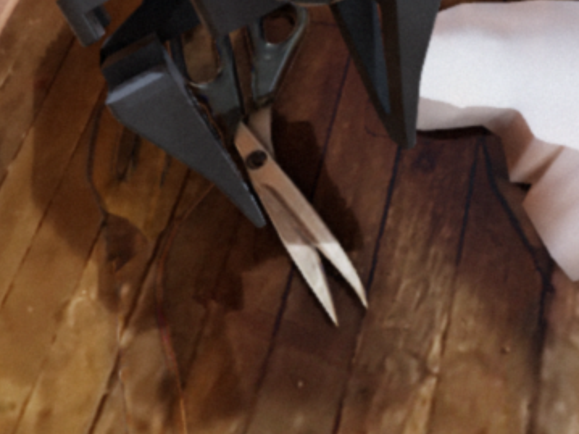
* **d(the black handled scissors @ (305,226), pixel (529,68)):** 12.9 centimeters
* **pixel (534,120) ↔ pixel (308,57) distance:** 11.7 centimeters
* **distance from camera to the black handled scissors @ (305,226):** 23.9 centimeters
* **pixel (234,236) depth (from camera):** 24.8 centimeters
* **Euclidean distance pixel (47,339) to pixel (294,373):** 12.3 centimeters
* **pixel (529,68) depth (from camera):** 24.1 centimeters
